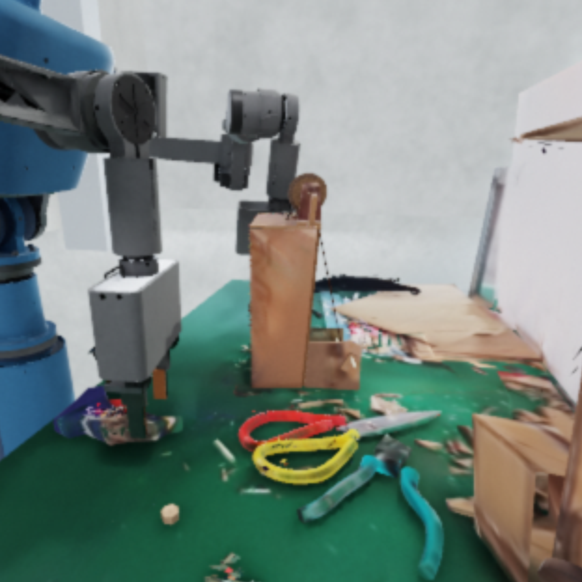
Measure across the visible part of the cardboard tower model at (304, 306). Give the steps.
Real size ≈ 27.5 cm
Edges: (304, 173), (304, 387)
Apparent size = 387 - 173 = 214 px
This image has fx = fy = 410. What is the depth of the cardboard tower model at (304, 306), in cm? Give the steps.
Distance = focal length × real size / apparent size = 410 × 27.5 / 214 = 52.7 cm
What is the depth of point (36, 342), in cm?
73.7
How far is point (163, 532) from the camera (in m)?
0.34
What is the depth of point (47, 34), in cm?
51.7
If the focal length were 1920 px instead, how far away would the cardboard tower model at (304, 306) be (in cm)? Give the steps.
Distance = focal length × real size / apparent size = 1920 × 27.5 / 214 = 246.7 cm
